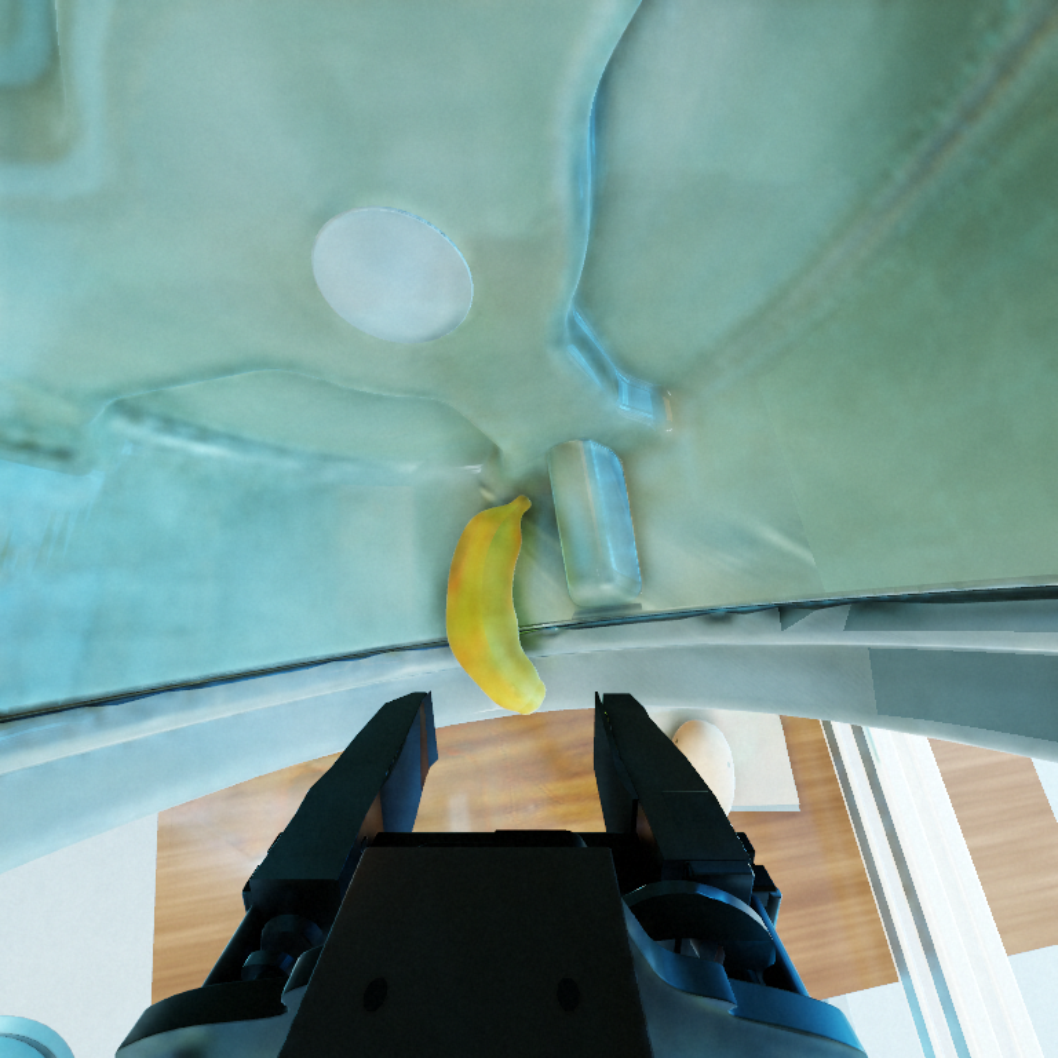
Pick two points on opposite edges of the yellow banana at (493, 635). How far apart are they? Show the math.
Real size ≈ 7.9 cm
Edges: (484, 511), (499, 706)
Size in the image = √((499 − 484)² + (706 − 511)²) = 196 px
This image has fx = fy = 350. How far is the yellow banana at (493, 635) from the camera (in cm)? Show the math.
Distance = focal length × real size / size in the image = 350 × 7.9 / 196 = 14.1 cm
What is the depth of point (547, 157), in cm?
5.1
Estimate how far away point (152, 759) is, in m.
0.114
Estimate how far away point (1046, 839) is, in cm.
24.5
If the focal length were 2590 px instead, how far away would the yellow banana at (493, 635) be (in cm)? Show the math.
Distance = focal length × real size / size in the image = 2590 × 7.9 / 196 = 104.4 cm
